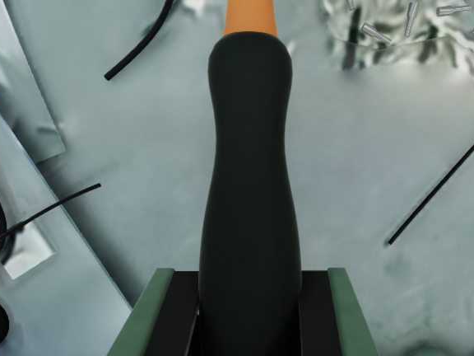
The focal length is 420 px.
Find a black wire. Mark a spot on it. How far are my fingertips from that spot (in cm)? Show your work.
Where the fingertips would meet: pixel (251, 308), depth ~ 10.7 cm
Black wire: pixel (161, 18), depth ~ 15.9 cm
Ahead = object depth - fingertip depth = 15.9 - 10.7 = 5.2 cm
Right of the fingertips ~ -3.7 cm
Down from the fingertips ~ -9.3 cm
Total distance = sqrt(ahead**2 + right**2 + down**2) = sqrt(5.2**2 + (-3.7)**2 + (-9.3)**2) = 11.3 cm
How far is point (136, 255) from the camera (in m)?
0.17
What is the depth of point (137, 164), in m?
0.17
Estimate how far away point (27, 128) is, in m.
0.17
